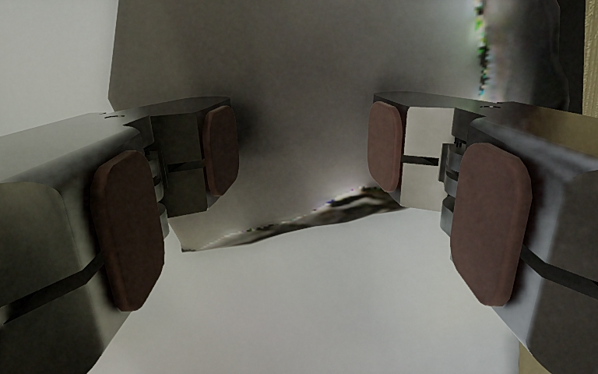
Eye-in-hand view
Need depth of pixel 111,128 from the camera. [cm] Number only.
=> 8
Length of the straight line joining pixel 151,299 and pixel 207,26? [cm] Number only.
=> 19
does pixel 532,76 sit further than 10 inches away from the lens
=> no
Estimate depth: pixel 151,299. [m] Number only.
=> 0.25
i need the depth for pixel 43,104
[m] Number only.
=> 0.17
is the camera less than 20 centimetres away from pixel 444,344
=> no
